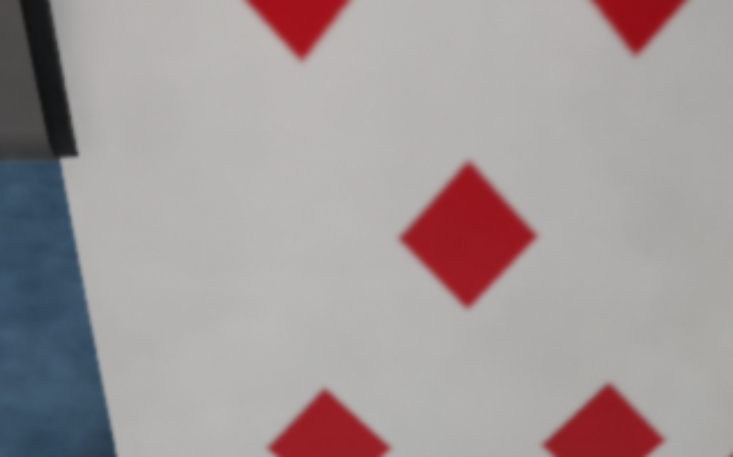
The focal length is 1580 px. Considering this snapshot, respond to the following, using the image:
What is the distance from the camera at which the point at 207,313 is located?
0.393 ft

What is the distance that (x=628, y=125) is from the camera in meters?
0.11

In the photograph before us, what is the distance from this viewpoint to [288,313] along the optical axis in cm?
11.9

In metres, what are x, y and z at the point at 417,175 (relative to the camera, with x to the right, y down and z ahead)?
(0.004, -0.004, 0.111)

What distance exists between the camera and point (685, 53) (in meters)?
0.10

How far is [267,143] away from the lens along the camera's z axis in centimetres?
11.0

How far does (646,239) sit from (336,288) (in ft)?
0.08

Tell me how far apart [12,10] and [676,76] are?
0.04 m

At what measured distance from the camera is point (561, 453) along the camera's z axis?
12.9 cm

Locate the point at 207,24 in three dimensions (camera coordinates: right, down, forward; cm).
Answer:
(-1.0, -1.3, 10.4)

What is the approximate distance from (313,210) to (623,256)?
0.02m

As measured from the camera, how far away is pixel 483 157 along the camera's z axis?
11.0 centimetres

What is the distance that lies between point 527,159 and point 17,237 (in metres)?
0.42

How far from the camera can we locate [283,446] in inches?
5.07

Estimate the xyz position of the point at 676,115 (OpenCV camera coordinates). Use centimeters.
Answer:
(2.1, -0.8, 10.8)

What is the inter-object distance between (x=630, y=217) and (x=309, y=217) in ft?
0.08

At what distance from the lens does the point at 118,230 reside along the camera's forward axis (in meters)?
0.12
